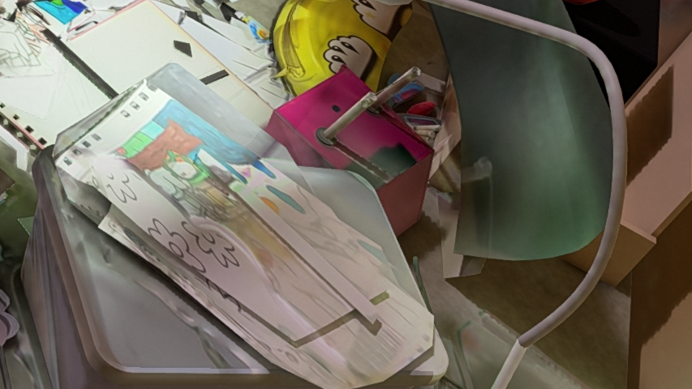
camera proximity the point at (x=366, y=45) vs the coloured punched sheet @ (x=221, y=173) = The coloured punched sheet @ (x=221, y=173).
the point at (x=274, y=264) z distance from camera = 1115 millimetres.
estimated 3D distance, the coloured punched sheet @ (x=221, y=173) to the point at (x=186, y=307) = 118 millimetres.
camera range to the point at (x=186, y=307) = 1063 millimetres.
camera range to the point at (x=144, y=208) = 1087 millimetres.
